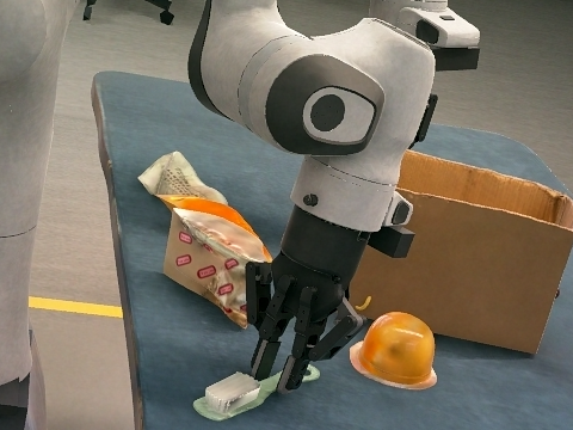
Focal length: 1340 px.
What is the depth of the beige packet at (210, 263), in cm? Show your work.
Physical size ≈ 8.5 cm
Edge pixels: (201, 296), (224, 218)
Size in pixels = √((224 − 201)² + (296 − 218)²) = 81 px
Distance from the camera = focal length × physical size / size in pixels = 1340 × 8.5 / 81 = 140.6 cm
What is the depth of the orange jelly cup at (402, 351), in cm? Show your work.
Physical size ≈ 8.9 cm
Edge pixels: (350, 351), (434, 351)
Size in pixels = 434 − 350 = 84 px
Distance from the camera = focal length × physical size / size in pixels = 1340 × 8.9 / 84 = 142.0 cm
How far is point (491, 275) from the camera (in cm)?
142.0
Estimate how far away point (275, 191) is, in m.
1.748
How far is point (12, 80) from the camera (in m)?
0.987
